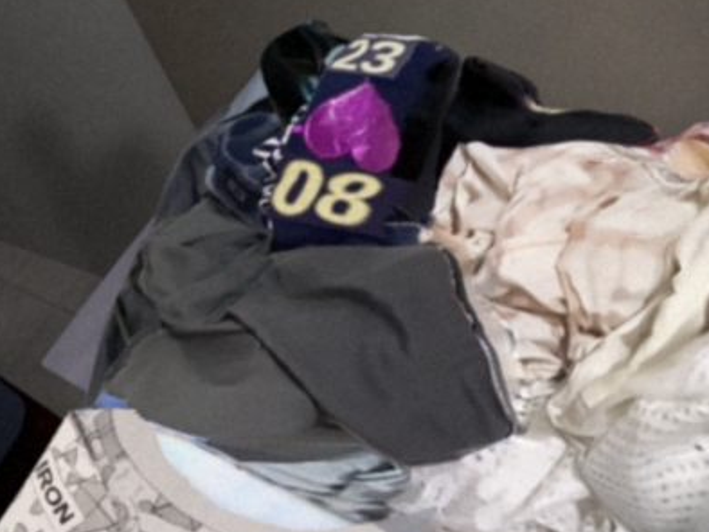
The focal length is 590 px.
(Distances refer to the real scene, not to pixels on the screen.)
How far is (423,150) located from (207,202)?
0.24 metres

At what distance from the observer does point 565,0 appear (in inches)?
21.73

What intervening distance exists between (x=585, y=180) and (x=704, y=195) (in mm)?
100

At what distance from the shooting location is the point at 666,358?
0.904ft

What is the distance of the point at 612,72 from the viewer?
592 millimetres

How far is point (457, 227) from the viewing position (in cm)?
51.7

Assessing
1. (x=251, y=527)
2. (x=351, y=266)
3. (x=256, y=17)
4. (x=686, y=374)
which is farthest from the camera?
(x=256, y=17)

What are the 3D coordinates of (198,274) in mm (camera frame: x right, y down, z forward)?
(-138, 6, 510)

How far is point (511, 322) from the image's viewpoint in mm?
420

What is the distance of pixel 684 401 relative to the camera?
258 millimetres

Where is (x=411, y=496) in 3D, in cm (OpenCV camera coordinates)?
(4.6, 17.3, 41.9)

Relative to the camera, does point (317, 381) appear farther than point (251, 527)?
Yes

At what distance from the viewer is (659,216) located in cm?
41.5

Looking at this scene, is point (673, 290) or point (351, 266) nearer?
point (673, 290)

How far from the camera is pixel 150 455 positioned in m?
0.36

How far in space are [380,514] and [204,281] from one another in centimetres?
25.3

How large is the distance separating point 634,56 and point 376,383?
17.88 inches
